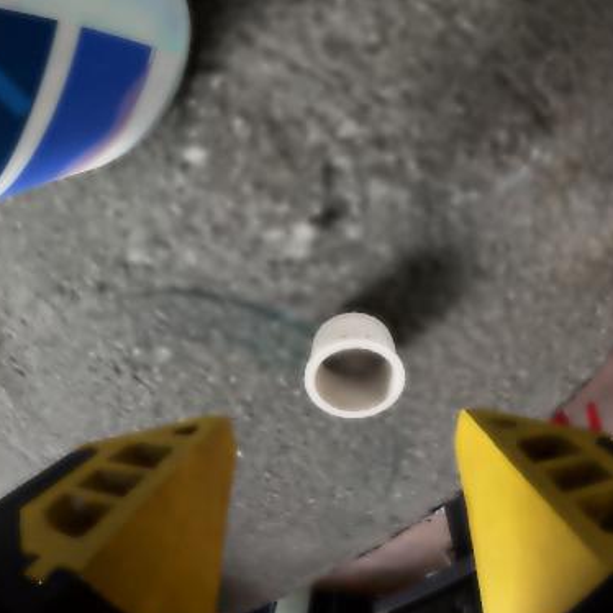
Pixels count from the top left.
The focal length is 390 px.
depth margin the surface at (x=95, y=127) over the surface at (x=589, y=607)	4.1cm
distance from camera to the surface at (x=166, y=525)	5.9cm
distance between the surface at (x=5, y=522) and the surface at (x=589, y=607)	8.2cm
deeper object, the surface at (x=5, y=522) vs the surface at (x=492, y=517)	The surface at (x=492, y=517)
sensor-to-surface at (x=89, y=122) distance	6.5cm
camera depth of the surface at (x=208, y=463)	8.1cm
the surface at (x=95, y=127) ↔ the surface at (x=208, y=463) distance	7.8cm
